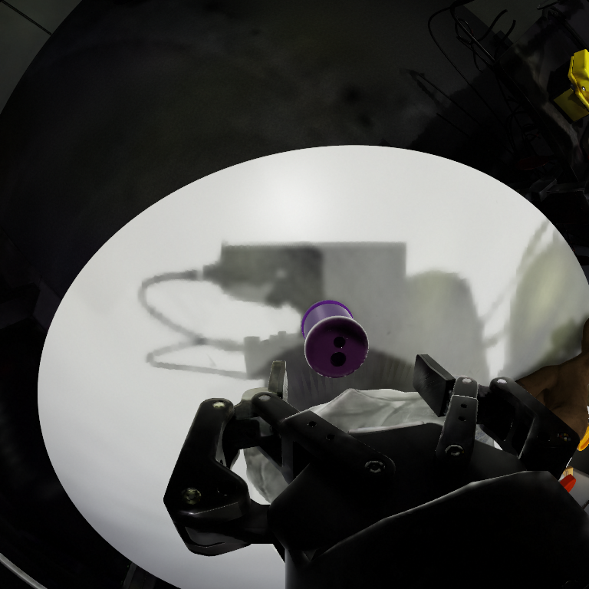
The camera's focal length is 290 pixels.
Q: For this image, determine the depth of the spot at (307, 83). (in cm)
A: Looks like 82.4 centimeters.
Q: Give the depth of the spot at (305, 417) relative to the camera. (in cm)
A: Estimated at 9.1 centimeters.
Q: Compute the depth of the spot at (530, 97) in camera coordinates. (in cm)
A: It's 19.1 centimeters away.
Q: How far from the camera would you say the spot at (276, 381) is? (in cm)
A: The depth is 13.2 centimeters.
